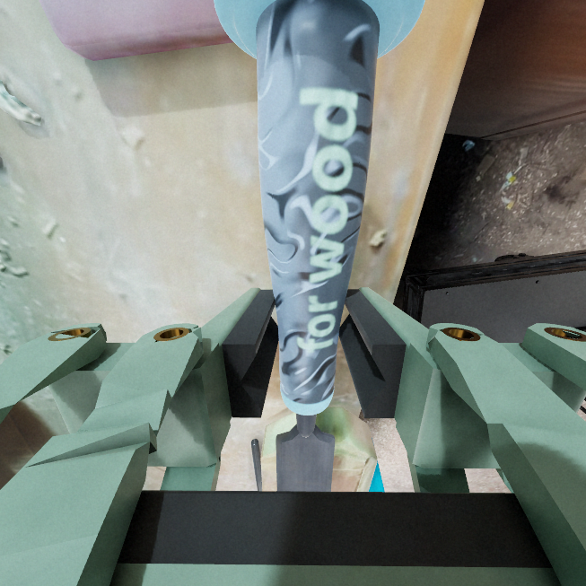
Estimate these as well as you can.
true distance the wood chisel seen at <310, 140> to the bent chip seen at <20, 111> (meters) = 0.144
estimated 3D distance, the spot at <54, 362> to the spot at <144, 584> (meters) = 0.036
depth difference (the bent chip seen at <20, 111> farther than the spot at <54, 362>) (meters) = 0.080
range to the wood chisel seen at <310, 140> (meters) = 0.061
